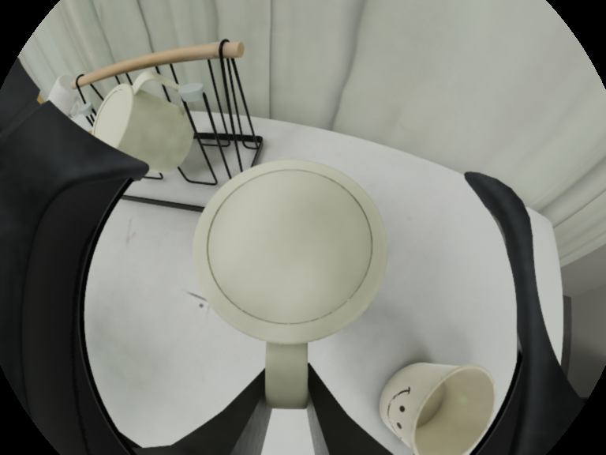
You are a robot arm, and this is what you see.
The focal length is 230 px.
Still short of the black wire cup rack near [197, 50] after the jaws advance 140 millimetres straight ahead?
Nope.
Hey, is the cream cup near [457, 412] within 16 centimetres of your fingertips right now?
Nope.
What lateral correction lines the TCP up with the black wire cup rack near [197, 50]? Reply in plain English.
To line the gripper up with the black wire cup rack near [197, 50], it needs to move 8 centimetres left.
